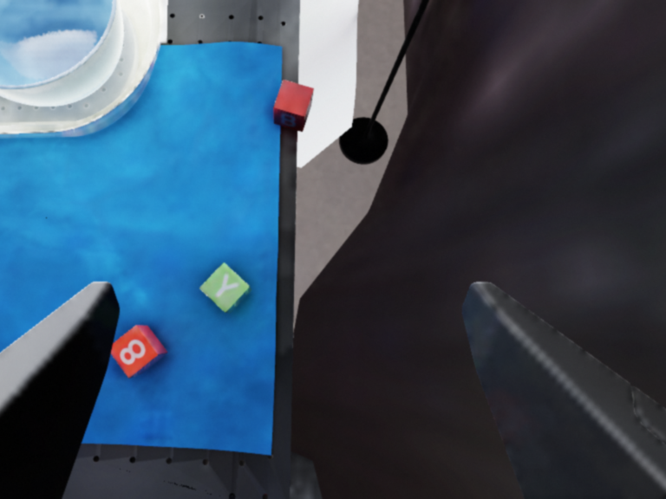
<question>Is the red cube near (288,113)'s width bigger than 7.3 cm? (Y/N)</question>
<answer>N</answer>
<question>Tell me how far into the scene the red cube near (288,113) sits, measured from the camera. Round it. Tell me briefly.</question>
<answer>Close to 37 cm.</answer>
